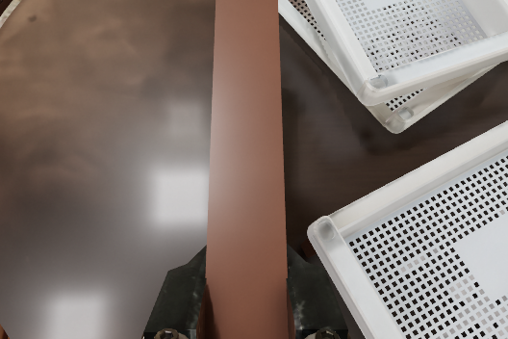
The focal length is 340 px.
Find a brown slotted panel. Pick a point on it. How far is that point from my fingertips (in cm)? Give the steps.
Where the fingertips would meet: at (246, 244), depth ~ 13.9 cm
Brown slotted panel: at (253, 108), depth ~ 11.6 cm
Forward = object depth - fingertip depth = 11.6 - 13.9 = -2.3 cm
Right of the fingertips ~ 0.2 cm
Down from the fingertips ~ -5.1 cm
Distance = sqrt(forward**2 + right**2 + down**2) = sqrt((-2.3)**2 + 0.2**2 + (-5.1)**2) = 5.6 cm
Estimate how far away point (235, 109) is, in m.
0.116
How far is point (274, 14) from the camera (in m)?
0.128
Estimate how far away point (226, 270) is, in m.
0.099
